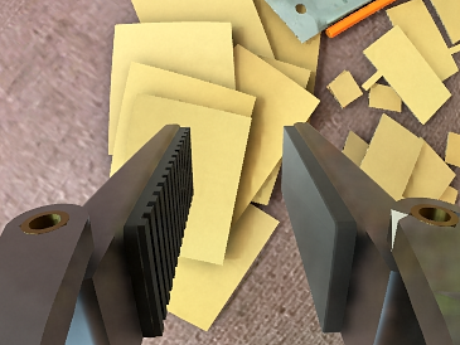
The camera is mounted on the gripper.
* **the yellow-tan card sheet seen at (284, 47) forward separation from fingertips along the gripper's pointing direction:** 6 inches
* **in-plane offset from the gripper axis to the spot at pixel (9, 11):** 6 inches left, then 3 inches up
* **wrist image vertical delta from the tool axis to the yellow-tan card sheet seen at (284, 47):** 1 inch up
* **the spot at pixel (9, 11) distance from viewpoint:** 8 inches
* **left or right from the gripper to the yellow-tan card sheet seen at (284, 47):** Right
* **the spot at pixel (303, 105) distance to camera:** 9 inches
